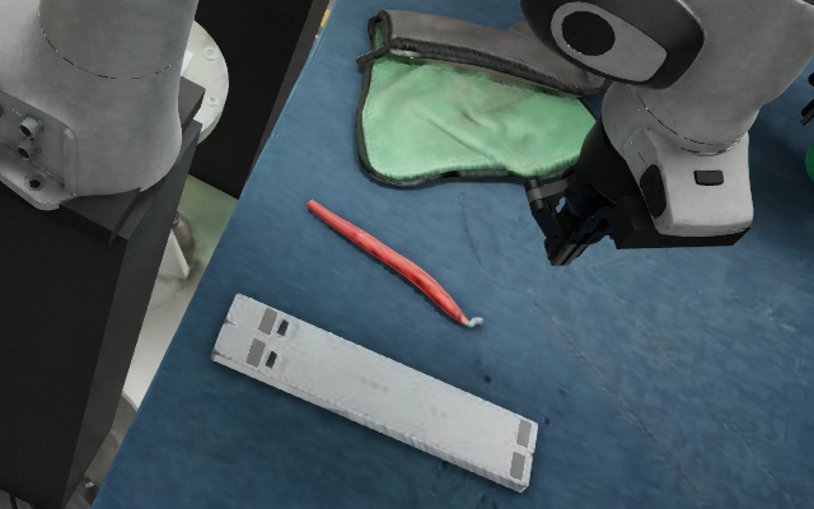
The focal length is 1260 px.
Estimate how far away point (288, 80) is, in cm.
164.9
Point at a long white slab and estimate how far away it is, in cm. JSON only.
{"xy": [453, 410], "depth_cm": 102.8}
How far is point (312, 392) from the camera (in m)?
0.996
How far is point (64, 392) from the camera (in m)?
1.309
